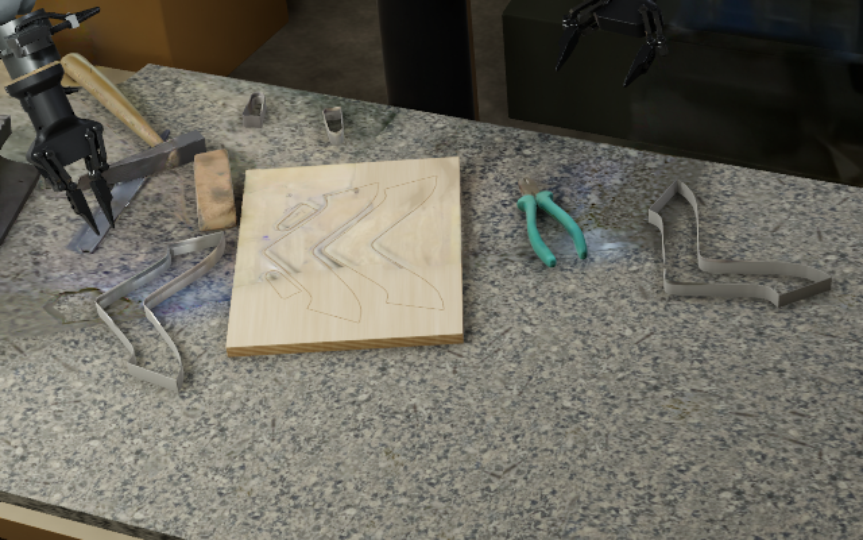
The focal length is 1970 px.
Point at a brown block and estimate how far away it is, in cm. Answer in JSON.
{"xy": [215, 195], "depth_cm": 241.3}
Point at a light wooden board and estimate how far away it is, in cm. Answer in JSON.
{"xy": [300, 285], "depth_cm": 229.5}
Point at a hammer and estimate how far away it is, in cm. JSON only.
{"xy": [132, 168], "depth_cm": 248.0}
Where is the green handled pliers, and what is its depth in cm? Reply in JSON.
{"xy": [579, 239], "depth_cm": 231.3}
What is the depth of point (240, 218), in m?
2.40
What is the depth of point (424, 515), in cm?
202.8
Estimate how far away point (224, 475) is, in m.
2.09
